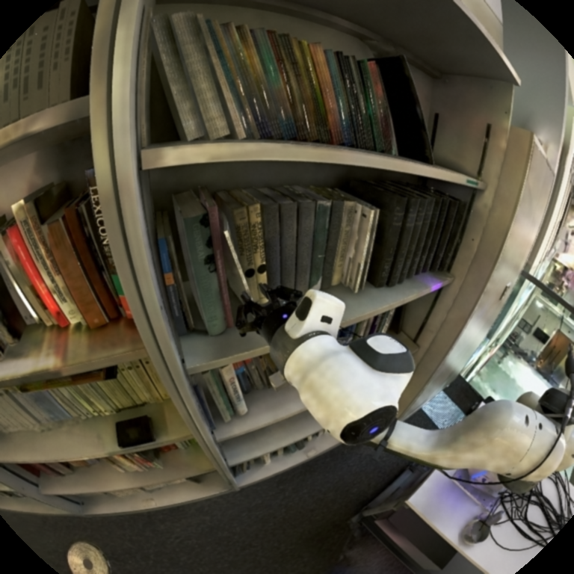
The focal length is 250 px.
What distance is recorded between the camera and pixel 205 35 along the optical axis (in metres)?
0.233

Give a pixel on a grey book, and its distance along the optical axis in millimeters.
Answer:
(184, 118), 318 millimeters

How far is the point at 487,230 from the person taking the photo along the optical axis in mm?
687

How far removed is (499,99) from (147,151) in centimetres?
99.5

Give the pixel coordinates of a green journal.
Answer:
(377, 131)

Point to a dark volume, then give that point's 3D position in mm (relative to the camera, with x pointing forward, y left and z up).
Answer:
[415,257], at (740, -417, 95)

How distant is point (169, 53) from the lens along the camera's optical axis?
0.240m

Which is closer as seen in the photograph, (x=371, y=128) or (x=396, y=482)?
(x=371, y=128)

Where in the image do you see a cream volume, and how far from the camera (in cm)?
(347, 232), 63.3 cm

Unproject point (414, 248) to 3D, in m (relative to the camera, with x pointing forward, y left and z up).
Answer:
(0.702, -0.391, 0.118)

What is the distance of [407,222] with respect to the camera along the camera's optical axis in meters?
0.615

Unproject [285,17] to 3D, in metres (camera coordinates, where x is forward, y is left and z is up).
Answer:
(0.372, 0.003, 0.675)

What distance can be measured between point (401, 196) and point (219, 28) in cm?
56.9

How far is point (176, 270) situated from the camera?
0.439 metres

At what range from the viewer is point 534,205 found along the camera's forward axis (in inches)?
26.89

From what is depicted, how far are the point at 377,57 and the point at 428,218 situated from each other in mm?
483

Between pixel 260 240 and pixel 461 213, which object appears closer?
pixel 260 240

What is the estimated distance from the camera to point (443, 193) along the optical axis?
0.756m

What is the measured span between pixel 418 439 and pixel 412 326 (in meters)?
0.877

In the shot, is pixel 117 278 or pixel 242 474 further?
pixel 242 474

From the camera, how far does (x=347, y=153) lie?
36.0 centimetres
